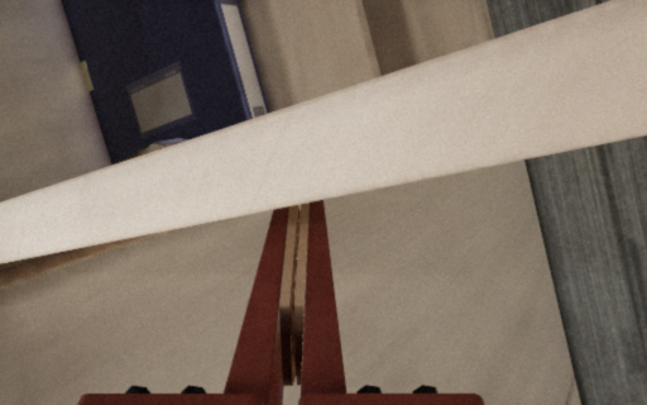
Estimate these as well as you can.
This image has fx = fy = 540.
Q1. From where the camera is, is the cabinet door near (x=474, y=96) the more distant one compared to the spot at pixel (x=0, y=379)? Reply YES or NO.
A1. NO

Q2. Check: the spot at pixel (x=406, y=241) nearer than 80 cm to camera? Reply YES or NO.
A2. YES

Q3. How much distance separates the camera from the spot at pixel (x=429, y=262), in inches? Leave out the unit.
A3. 19.4

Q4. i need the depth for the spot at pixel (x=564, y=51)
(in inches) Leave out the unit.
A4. 2.8

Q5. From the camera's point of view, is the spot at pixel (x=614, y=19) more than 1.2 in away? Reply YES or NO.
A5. YES

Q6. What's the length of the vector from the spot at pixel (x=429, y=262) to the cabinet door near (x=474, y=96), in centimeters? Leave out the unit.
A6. 42.5

